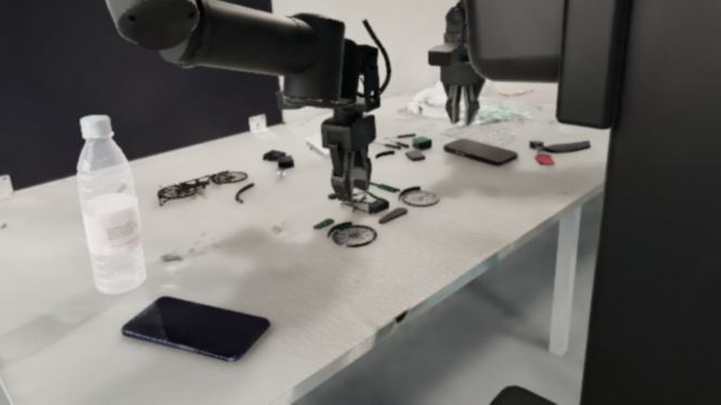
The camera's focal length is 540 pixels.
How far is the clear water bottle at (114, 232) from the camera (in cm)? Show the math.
Physical size: about 20.5 cm
Edges: (97, 138), (125, 292)
Size in the image = sqrt((125 - 97)^2 + (292 - 138)^2) = 157 px
Depth = focal length * physical size / size in the image = 540 * 20.5 / 157 = 70.5 cm
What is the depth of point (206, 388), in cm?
53.5
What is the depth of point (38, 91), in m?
1.04
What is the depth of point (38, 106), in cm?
105.1
